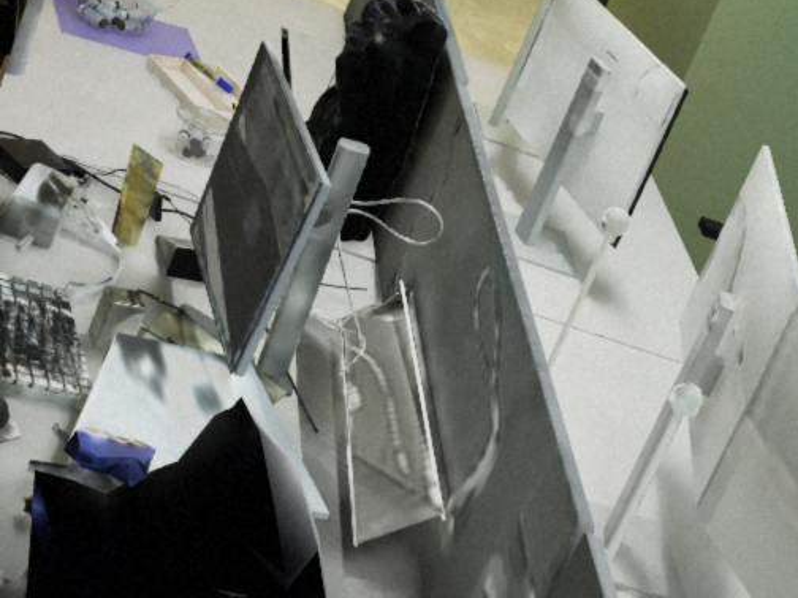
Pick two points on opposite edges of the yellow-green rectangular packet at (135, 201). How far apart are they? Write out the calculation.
True span ≈ 17.0 cm
Edge pixels: (124, 243), (148, 153)
Apparent span = √((148 − 124)² + (243 − 153)²) = 93 px
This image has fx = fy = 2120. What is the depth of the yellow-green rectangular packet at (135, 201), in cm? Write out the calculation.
Distance = focal length × true span ÷ apparent span = 2120 × 17.0 ÷ 93 = 387.5 cm
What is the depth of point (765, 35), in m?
5.815
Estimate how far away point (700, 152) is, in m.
5.928
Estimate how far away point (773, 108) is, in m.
5.899
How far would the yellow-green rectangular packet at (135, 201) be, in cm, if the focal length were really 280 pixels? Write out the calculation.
Distance = focal length × true span ÷ apparent span = 280 × 17.0 ÷ 93 = 51.2 cm
